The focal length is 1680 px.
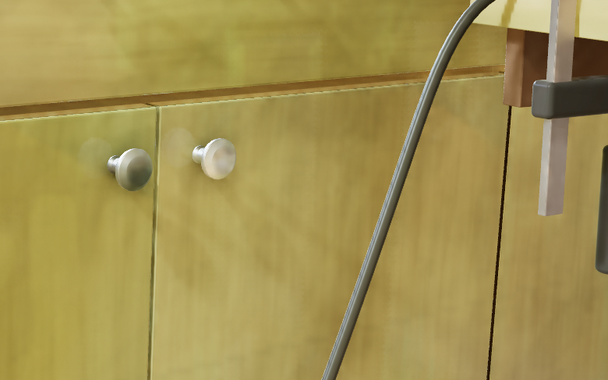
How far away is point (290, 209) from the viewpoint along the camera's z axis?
1.326 m

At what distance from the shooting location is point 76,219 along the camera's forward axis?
1.181 metres

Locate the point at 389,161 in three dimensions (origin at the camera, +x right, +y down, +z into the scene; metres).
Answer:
(0.071, -0.024, 1.395)

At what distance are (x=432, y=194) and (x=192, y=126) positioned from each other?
0.282 metres

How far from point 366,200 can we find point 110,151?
274mm

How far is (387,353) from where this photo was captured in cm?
143.9

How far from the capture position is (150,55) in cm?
120.0

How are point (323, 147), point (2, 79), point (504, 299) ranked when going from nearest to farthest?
point (2, 79) → point (323, 147) → point (504, 299)

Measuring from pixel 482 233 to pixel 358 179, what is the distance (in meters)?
0.175

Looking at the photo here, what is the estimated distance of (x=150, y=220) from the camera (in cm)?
122.8

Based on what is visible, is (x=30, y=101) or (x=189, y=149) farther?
(x=189, y=149)

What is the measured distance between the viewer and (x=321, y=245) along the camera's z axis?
4.455ft

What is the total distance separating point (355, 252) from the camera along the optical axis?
138.7cm

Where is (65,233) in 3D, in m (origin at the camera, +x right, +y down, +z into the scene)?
(-0.167, 0.031, 1.177)

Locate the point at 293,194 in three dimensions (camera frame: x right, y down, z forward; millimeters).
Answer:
(-8, 4, 1325)

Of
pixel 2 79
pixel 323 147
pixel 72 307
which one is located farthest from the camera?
pixel 323 147

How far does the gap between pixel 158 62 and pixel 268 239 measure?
18.7 centimetres

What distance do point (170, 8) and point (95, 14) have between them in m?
0.066

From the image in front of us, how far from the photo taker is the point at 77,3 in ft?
3.764

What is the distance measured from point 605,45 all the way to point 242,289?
333mm

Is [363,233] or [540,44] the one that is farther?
[363,233]

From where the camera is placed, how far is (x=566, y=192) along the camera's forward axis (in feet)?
5.156

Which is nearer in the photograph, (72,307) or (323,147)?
(72,307)
